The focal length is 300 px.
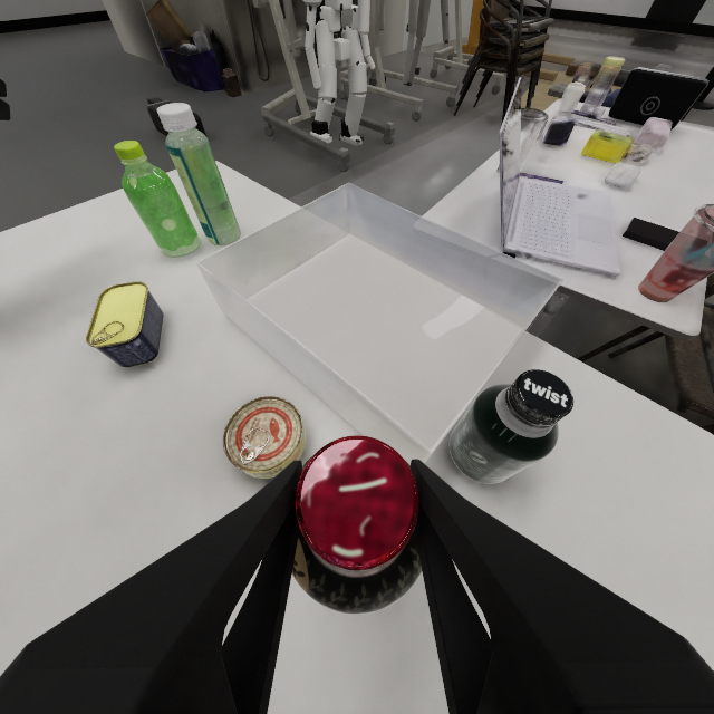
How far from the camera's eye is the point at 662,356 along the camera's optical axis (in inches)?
52.99

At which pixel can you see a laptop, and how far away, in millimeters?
(581, 223), 718 millimeters

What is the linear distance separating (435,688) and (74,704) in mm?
283

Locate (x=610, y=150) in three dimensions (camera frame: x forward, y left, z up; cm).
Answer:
(91.6, -78.0, 63.6)

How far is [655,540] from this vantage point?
0.27 m

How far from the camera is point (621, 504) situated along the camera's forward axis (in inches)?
11.09

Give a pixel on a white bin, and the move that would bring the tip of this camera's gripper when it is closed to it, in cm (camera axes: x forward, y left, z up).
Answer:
(374,333), offset (28.5, -2.3, 7.5)

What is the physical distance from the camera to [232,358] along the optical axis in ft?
1.23

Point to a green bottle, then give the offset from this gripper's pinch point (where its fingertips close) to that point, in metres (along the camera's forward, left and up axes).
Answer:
(175, 224), offset (0.337, 0.273, 0.242)

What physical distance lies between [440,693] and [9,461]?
1.449 ft

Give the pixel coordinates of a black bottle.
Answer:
[499, 436]

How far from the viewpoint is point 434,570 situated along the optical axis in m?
0.09

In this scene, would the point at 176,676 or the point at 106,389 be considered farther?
the point at 106,389

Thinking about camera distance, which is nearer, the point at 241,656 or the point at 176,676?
the point at 176,676

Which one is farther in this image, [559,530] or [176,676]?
[559,530]

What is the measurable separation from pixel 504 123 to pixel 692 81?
106.8 cm

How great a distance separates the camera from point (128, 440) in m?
0.32

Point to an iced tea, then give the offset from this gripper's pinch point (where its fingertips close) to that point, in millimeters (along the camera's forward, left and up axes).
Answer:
(690, 249), offset (390, -561, 225)

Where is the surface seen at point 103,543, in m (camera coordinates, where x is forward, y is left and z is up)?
(0.262, 0.223, -0.164)

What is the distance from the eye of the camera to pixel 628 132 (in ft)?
3.50

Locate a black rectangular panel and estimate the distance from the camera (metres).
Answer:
[678, 96], 1.016 metres

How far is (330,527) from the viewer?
0.08 m

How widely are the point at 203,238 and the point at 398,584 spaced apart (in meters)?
0.58
